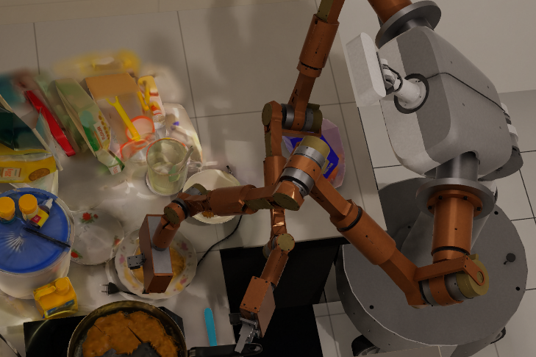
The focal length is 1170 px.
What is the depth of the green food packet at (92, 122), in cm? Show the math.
Actual size: about 7.7 cm
Edges: (78, 131), (103, 116)
Size in pixels = sqrt((103 - 78)^2 + (131 - 116)^2) = 29 px
Distance = focal length * actual size / size in pixels = 1170 * 7.7 / 29 = 310.7 cm
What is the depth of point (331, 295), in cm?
366.3
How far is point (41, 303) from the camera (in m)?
2.761
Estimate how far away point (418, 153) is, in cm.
245.6
